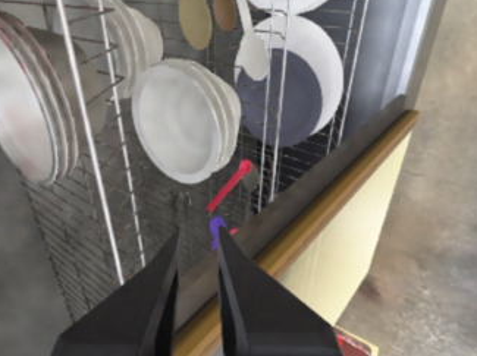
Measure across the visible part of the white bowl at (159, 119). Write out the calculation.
Physical span ≈ 17.3 cm
Opposite edges: (148, 67), (204, 178)
Span in pixels = √((204 − 148)² + (178 − 67)²) = 124 px
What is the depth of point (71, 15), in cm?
54.8
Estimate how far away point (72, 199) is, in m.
0.724
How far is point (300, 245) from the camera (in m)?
0.503
